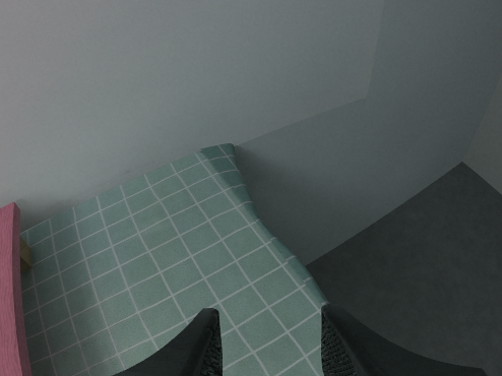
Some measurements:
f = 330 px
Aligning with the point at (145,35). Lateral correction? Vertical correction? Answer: 6.3 in to the left, then 8.5 in up
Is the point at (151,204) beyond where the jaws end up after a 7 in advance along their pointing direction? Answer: Yes
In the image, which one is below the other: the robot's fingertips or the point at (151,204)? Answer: The robot's fingertips
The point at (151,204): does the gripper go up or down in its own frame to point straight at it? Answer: Down
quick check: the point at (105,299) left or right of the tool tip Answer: Left
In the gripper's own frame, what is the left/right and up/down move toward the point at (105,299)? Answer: 8.3 in to the left, then 5.5 in down
